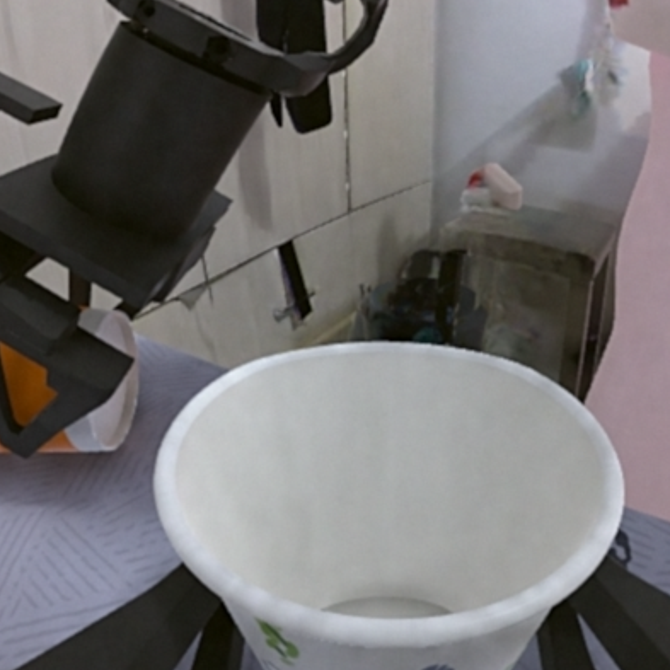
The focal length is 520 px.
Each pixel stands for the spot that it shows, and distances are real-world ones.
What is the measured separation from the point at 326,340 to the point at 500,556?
0.914m

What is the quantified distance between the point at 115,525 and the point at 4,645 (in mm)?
61

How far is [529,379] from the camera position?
0.097 meters

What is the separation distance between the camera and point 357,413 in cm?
11.3

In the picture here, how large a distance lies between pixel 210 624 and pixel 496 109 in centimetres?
118.5

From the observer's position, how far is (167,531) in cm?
6.4

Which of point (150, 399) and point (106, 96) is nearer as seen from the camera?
point (106, 96)

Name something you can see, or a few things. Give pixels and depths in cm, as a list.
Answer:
- white paper cup [433,568]: 12.4 cm
- stool [488,237]: 72.9 cm

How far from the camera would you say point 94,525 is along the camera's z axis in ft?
0.558

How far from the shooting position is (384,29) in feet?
2.974

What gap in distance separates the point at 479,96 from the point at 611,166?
0.329 meters

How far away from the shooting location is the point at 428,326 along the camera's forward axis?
36.79 inches

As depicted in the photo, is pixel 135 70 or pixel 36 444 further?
pixel 36 444

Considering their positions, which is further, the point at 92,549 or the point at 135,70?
the point at 92,549

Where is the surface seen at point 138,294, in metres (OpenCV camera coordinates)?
(-0.053, -0.012, 0.134)

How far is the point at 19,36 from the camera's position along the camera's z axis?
415 millimetres

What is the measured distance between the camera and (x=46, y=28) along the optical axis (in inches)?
17.16

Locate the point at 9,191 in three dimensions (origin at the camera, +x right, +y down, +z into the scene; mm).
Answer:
(-96, -45, 132)
